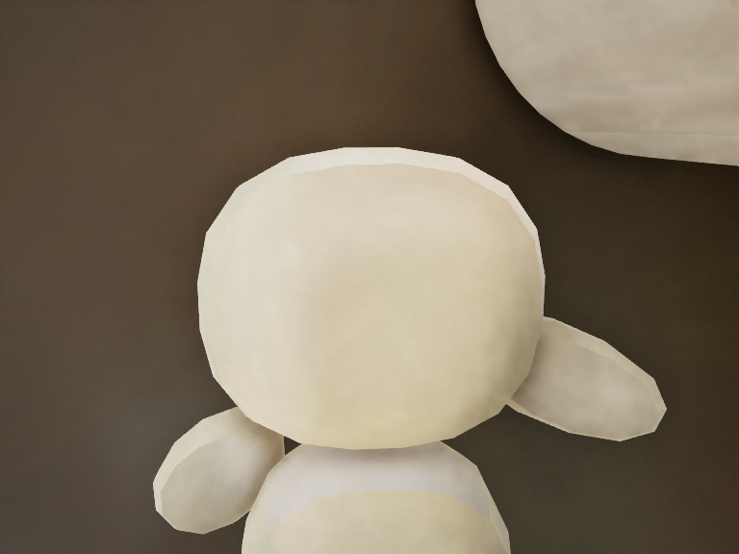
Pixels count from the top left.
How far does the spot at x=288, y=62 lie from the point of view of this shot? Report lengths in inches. Around 5.9 inches.
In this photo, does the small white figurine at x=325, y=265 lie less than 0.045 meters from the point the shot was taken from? Nope.
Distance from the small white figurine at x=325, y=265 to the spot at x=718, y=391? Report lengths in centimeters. Around 12.3 centimeters.
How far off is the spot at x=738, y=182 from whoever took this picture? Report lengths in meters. Around 0.161 meters.
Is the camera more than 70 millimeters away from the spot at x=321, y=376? Yep.
